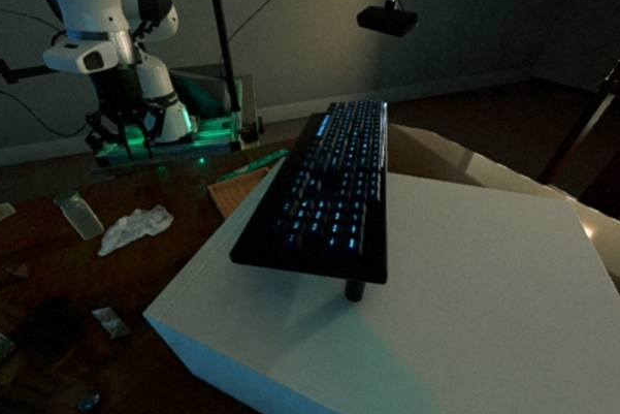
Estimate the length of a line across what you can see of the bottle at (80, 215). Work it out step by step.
True span: about 8.7 cm
Edge pixels: (72, 204), (94, 236)
Span in pixels = sqrt((94 - 72)^2 + (236 - 204)^2) = 39 px
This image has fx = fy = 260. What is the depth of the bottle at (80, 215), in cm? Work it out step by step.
Distance from the camera = focal length * true span / span in pixels = 260 * 8.7 / 39 = 58.0 cm
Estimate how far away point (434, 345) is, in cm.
21.3
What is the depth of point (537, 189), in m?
0.61
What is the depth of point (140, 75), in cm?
77.2
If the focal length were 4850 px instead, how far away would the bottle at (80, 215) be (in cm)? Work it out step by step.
Distance from the camera = focal length * true span / span in pixels = 4850 * 8.7 / 39 = 1081.9 cm
